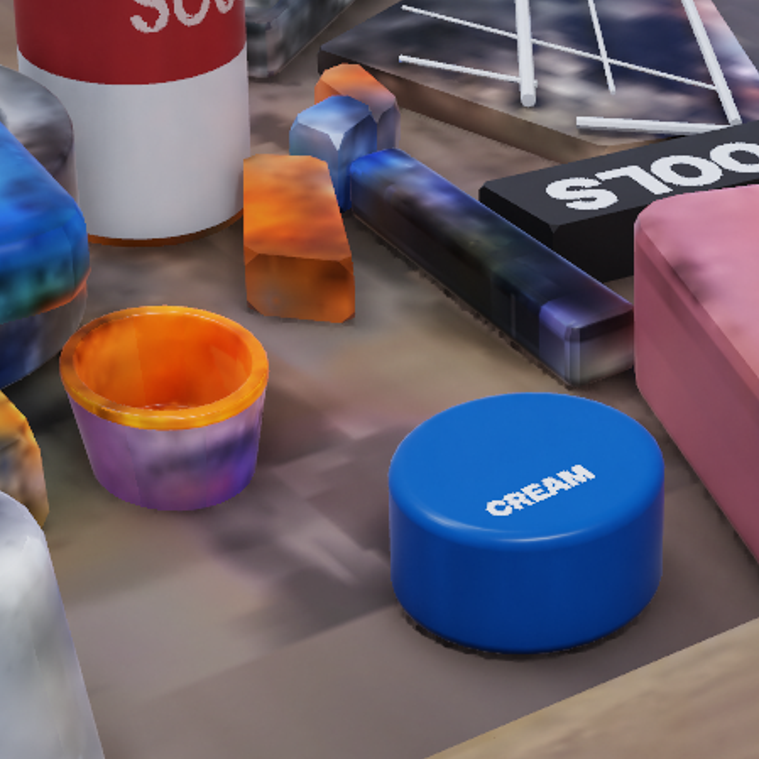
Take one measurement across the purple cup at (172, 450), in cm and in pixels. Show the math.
Actual size ~ 3.9 cm
Edges: (88, 453), (258, 448)
Size in pixels = sqrt((258 - 88)**2 + (453 - 448)**2) = 170 px
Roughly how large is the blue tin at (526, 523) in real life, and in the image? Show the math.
Actual size ~ 5.8 cm
Edges: (389, 523), (663, 523)
Size in pixels = 663 - 389 = 274 px
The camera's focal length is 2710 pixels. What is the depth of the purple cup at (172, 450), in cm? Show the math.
Distance from the camera = focal length * actual size / size in pixels = 2710 * 3.9 / 170 = 62.2 cm
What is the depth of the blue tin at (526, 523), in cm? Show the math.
Distance from the camera = focal length * actual size / size in pixels = 2710 * 5.8 / 274 = 57.4 cm
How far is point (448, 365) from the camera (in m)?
0.68
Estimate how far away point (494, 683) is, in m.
0.56
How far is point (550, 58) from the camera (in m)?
0.82
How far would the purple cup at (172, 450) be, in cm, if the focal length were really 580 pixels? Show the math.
Distance from the camera = focal length * actual size / size in pixels = 580 * 3.9 / 170 = 13.3 cm
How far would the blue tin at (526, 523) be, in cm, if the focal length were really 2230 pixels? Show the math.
Distance from the camera = focal length * actual size / size in pixels = 2230 * 5.8 / 274 = 47.2 cm
